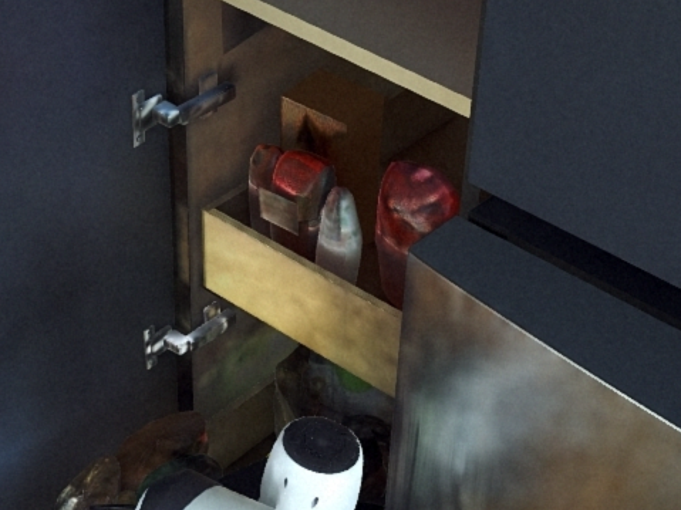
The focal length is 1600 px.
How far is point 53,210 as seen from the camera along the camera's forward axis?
1.565 m

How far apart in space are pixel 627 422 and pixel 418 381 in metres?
0.232

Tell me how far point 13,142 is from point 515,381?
1.739ft

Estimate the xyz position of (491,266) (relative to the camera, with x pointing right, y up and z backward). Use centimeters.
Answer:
(12.3, -0.9, -130.8)

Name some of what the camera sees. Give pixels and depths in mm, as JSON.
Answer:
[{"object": "brown bag", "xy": [140, 459], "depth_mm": 1727}]

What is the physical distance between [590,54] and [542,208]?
0.157 meters

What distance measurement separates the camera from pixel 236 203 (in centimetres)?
173.0

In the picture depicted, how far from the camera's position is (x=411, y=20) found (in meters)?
1.483

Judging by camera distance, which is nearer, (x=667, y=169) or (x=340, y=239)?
(x=667, y=169)

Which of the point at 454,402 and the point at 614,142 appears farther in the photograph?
the point at 454,402

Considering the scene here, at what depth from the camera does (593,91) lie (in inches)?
48.36

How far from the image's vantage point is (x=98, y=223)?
1.626m

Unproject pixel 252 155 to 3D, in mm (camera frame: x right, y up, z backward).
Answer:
(-94, 106, -1706)

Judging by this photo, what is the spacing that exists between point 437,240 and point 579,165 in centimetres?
13.8

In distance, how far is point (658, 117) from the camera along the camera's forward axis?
1198mm

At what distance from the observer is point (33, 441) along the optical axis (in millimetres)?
1700

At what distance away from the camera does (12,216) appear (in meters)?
1.524

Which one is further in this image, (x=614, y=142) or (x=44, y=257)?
(x=44, y=257)
